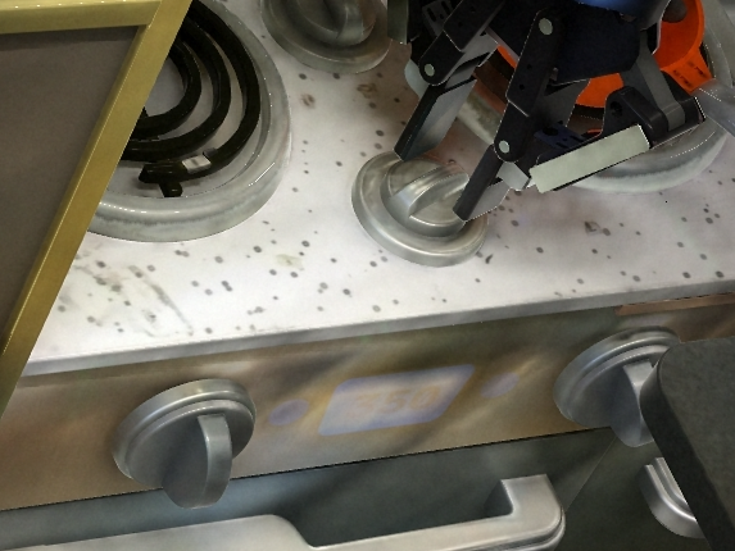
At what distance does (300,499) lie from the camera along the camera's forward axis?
135.0 cm

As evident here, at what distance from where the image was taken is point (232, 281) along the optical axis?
1239 mm

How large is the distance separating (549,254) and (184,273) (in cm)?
15.2

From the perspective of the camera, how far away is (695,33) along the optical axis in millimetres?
1345

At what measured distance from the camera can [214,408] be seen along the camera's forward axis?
4.060 ft

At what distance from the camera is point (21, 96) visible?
1.06 meters

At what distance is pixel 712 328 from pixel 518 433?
87 millimetres

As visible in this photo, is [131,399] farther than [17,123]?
Yes

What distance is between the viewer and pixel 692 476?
1.07m

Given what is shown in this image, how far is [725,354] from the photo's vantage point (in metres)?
1.10

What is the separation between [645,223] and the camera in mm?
1334

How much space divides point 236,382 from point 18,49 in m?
0.24

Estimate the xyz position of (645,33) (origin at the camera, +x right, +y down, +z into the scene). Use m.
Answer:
(0.095, -0.083, 1.189)

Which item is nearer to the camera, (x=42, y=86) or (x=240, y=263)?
(x=42, y=86)

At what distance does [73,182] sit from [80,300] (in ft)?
0.36

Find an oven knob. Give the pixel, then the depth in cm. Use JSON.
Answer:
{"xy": [182, 440], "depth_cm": 124.6}

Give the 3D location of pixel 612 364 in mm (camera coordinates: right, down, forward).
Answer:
(94, 34, 1330)

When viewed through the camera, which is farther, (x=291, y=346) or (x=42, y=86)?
(x=291, y=346)
